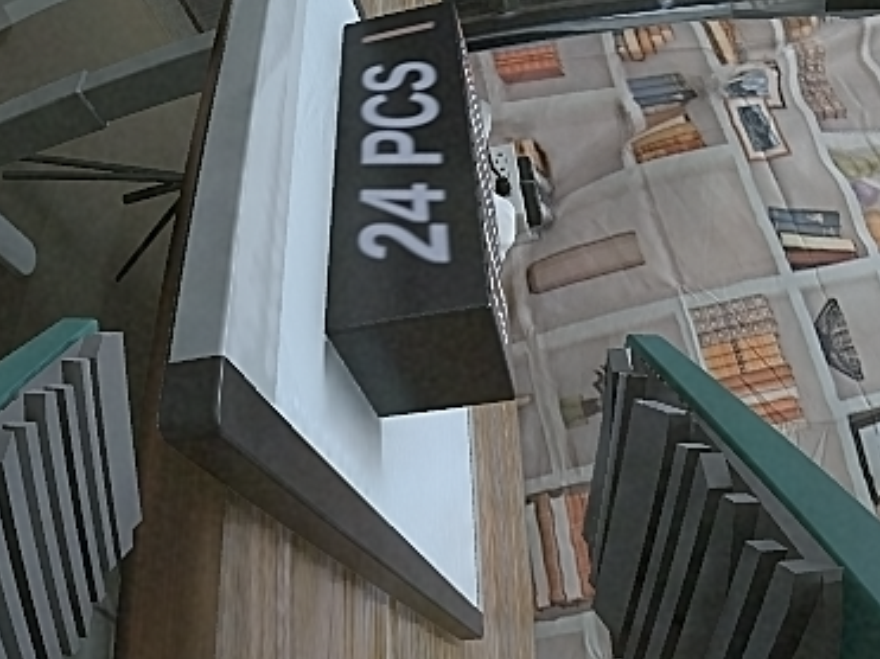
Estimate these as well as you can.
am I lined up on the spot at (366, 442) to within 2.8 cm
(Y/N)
N
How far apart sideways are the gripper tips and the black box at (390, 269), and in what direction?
Right: 0.5 cm
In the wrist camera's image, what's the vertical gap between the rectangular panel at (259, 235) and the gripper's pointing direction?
Up: 0.9 cm
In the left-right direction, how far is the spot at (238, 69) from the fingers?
Left: 2.9 cm
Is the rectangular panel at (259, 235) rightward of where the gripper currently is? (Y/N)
N
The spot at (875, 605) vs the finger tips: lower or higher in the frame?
Lower
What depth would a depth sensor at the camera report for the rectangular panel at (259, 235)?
Approximately 14.1 cm
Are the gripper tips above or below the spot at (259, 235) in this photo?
Below
